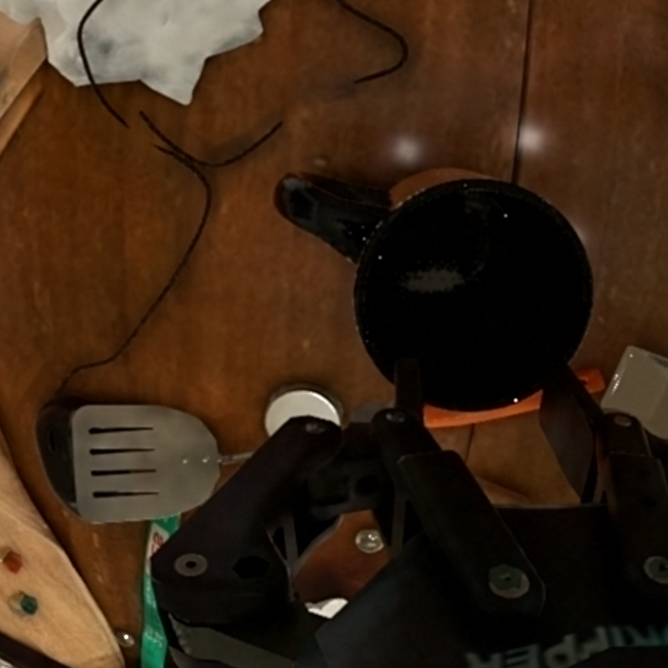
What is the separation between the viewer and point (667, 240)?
25.1 centimetres

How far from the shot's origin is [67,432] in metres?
0.296

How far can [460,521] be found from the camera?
0.267ft

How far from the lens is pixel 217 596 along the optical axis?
7.3 centimetres

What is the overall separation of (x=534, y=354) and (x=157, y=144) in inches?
8.21

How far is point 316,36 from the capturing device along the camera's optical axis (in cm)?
23.7

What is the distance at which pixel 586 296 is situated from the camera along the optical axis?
0.561 ft

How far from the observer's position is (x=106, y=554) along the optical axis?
365mm

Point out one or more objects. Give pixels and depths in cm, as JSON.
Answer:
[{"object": "slotted spatula", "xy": [182, 436], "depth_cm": 30.5}, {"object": "black cup", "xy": [465, 245], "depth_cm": 25.9}]

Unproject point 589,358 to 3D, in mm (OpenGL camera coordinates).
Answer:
(142, -12, -279)

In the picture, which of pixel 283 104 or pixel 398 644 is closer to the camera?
pixel 398 644

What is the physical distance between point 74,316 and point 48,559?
0.659 ft

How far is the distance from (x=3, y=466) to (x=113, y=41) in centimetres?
28.1

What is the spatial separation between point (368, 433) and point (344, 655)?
0.216 ft

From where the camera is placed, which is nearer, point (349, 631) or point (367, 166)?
point (349, 631)

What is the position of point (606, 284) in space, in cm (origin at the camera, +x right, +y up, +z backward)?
(14.4, 2.8, -26.4)

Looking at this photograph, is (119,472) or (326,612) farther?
(326,612)

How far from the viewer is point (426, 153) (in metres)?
0.252
